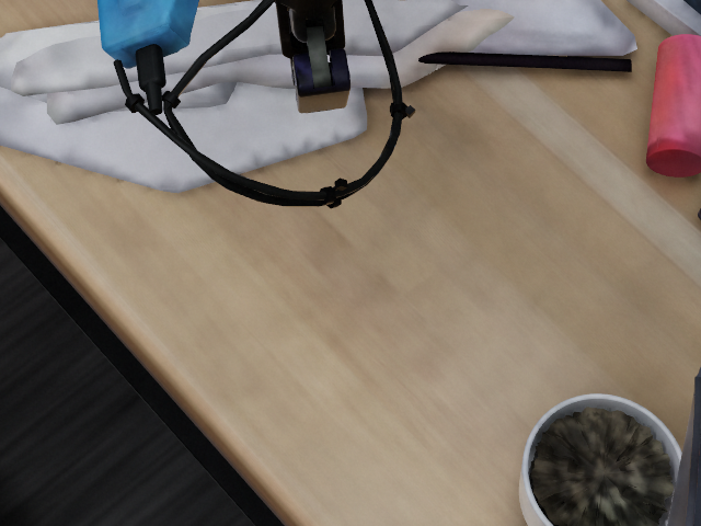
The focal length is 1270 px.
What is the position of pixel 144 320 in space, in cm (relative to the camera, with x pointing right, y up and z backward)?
(-12.0, -3.3, -73.6)

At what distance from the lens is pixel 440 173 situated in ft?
2.529

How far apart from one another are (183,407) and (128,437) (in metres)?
1.040

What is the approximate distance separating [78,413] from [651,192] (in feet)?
3.815

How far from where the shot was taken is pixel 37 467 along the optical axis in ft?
5.660

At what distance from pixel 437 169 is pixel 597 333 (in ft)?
0.455

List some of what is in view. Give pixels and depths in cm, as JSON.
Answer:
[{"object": "pink roll", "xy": [679, 153], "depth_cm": 74.1}]

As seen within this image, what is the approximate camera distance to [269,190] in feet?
1.894

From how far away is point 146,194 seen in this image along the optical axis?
76.7 cm

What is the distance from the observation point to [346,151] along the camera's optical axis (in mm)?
777

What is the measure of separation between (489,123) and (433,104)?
37 mm

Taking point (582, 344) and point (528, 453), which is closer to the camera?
point (528, 453)

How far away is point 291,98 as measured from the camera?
787 millimetres

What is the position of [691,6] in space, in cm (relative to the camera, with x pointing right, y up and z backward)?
(21.2, 16.0, -78.9)

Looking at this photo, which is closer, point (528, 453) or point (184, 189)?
point (528, 453)

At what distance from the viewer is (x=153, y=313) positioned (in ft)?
2.419

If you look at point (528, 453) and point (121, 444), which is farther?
point (121, 444)

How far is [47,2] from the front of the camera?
821mm
